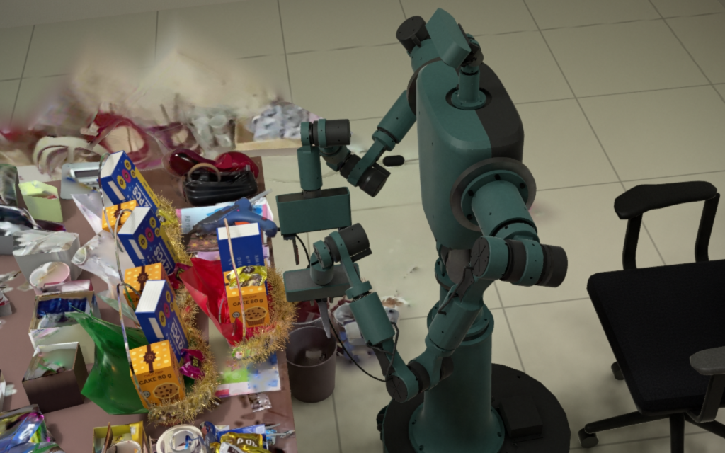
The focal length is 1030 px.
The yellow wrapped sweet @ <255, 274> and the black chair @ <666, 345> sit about four feet from each other.
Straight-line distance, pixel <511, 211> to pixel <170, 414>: three feet.
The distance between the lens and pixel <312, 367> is ten feet.
